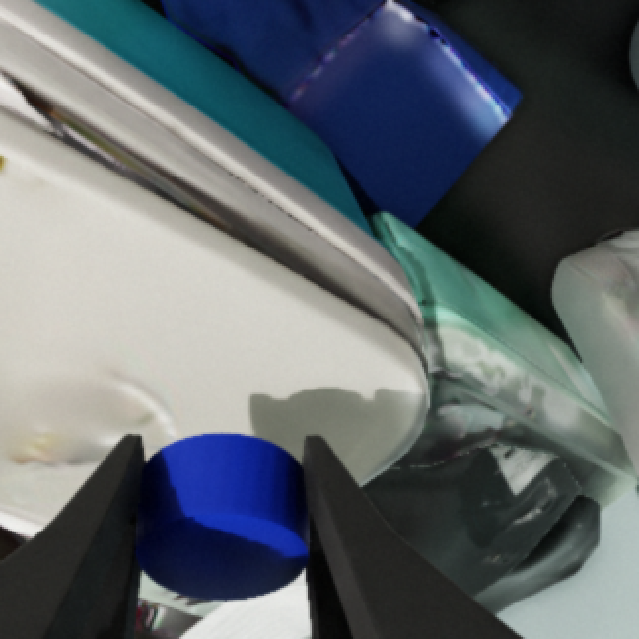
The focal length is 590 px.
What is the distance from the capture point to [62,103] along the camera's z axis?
4.99 inches

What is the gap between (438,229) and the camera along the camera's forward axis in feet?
1.250

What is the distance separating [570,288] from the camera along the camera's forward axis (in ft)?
1.285

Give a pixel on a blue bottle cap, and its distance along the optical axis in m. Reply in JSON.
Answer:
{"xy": [231, 494], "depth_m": 0.093}

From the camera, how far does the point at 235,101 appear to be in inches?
9.39

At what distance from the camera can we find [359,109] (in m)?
0.311

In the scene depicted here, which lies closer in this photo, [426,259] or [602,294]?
[426,259]

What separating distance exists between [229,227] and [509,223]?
27.3 centimetres

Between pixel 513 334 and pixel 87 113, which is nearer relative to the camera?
pixel 87 113

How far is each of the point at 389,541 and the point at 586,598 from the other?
41.9 centimetres

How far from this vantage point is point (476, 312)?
12.55 inches

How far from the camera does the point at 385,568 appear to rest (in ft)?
0.228

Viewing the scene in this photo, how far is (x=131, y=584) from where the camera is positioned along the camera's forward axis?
93 mm

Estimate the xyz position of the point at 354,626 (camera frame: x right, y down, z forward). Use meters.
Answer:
(0.005, 0.039, 0.068)

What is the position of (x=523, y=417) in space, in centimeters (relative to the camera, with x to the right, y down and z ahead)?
(10.6, 5.3, 29.3)

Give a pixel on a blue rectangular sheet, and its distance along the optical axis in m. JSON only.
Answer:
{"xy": [367, 68], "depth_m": 0.297}

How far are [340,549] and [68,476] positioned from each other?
0.136 meters

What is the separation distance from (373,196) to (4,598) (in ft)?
1.051

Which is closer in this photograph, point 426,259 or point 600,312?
point 426,259
